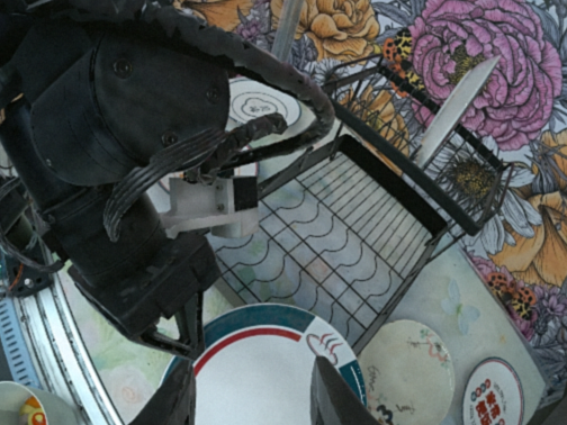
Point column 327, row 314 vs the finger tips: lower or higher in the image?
Higher

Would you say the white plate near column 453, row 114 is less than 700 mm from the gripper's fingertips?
Yep

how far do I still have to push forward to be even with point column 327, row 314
30.2 cm

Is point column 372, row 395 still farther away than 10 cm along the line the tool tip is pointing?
Yep

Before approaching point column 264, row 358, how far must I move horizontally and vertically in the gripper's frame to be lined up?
1.1 cm to the right; 13.5 cm down

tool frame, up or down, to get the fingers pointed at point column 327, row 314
Down

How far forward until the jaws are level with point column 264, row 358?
12.2 cm

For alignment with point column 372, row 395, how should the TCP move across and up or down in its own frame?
18.1 cm to the right; 31.7 cm down

